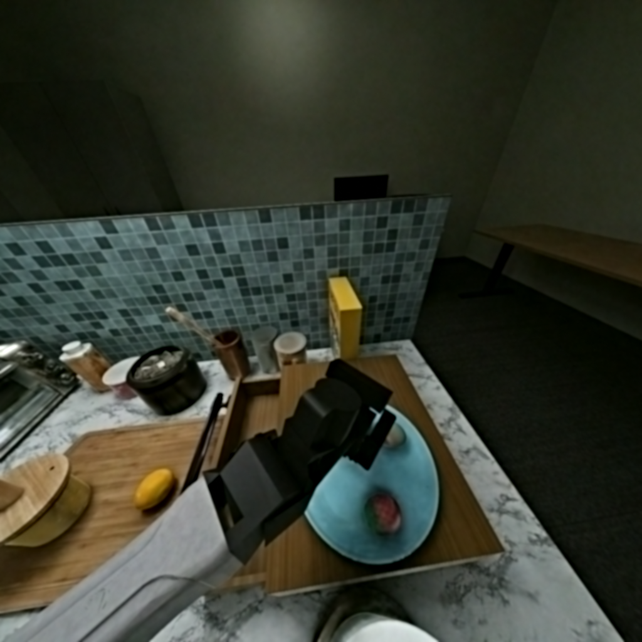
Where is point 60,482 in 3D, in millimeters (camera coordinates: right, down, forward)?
(-478, 296, 377)

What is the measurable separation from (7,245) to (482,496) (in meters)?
1.264

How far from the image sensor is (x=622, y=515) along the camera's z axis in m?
0.891

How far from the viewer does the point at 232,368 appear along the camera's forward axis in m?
0.662

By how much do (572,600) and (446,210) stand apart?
0.796m

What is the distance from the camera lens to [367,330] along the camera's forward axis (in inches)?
31.75

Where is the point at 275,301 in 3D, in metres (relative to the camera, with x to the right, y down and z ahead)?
(-0.153, -0.064, 0.690)

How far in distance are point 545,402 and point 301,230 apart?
1848 millimetres

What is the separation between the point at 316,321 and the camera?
755mm

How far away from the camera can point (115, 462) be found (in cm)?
49.9

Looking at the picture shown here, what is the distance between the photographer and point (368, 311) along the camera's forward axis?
29.69 inches

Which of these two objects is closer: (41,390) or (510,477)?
(41,390)

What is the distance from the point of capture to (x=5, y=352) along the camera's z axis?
1.872 ft

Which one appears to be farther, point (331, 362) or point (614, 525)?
point (614, 525)

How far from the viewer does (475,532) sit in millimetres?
308

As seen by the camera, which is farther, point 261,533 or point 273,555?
point 273,555

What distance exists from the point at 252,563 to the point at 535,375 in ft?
6.643
